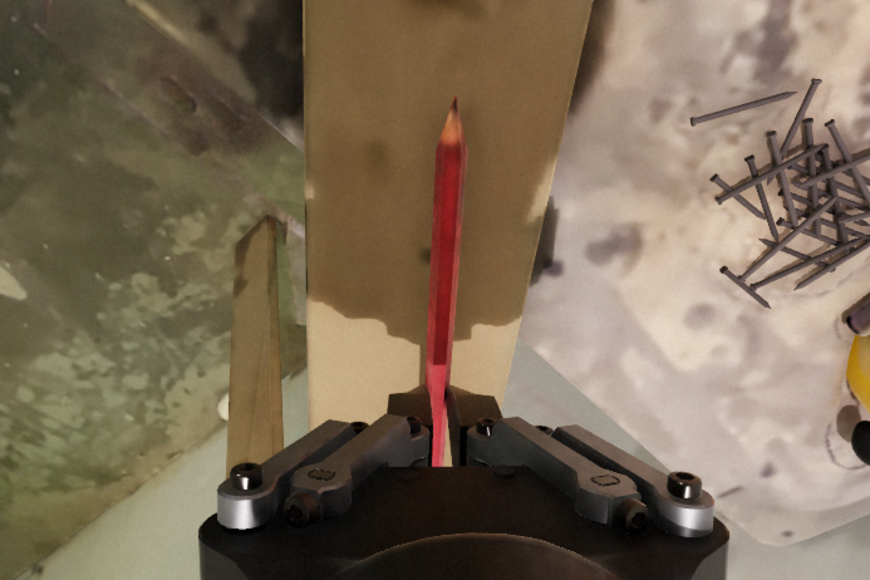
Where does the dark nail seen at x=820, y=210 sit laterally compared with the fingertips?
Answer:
14 cm to the right.
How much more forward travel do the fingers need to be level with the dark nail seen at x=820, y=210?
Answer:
Around 1 cm to go.
